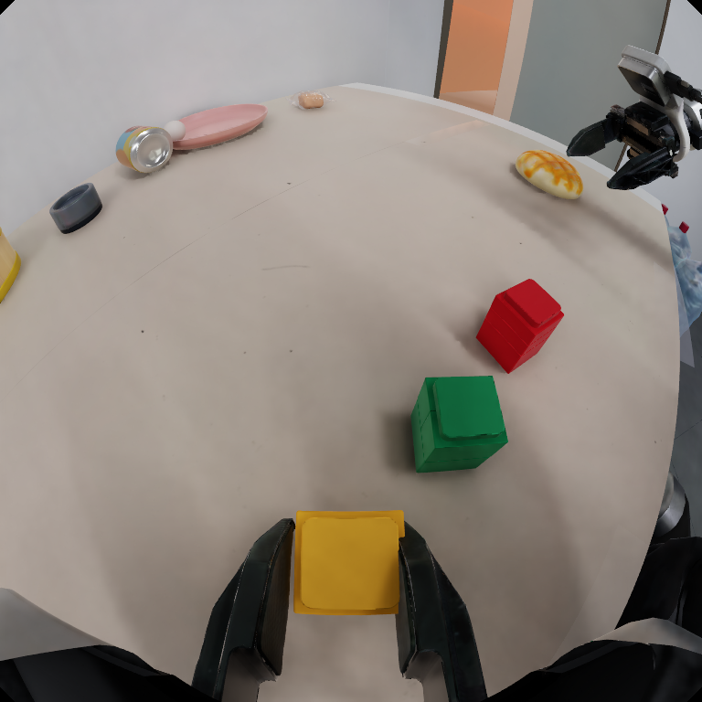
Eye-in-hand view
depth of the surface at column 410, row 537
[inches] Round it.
3 in

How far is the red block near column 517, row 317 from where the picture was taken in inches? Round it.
6 in

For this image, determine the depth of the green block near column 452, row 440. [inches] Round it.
5 in

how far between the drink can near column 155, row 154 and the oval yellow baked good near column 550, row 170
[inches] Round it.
20 in

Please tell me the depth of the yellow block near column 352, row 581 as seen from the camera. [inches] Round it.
3 in

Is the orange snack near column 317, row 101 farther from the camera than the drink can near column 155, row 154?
Yes

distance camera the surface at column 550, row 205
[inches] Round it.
12 in

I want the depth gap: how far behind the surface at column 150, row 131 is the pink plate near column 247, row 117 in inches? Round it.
6 in

